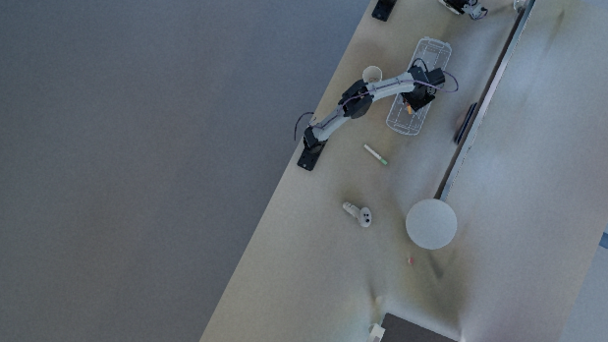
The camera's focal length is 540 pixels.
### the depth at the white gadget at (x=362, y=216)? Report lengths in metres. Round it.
Estimated at 2.1 metres.

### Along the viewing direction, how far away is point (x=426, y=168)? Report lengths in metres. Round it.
2.1 metres from the camera.

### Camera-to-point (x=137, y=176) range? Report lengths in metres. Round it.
I'd estimate 3.2 metres.

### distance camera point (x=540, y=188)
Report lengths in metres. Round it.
Estimated at 2.0 metres.

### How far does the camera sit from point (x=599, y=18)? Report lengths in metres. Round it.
The camera is 2.1 metres from point (x=599, y=18).

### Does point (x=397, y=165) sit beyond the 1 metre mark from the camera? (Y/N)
Y

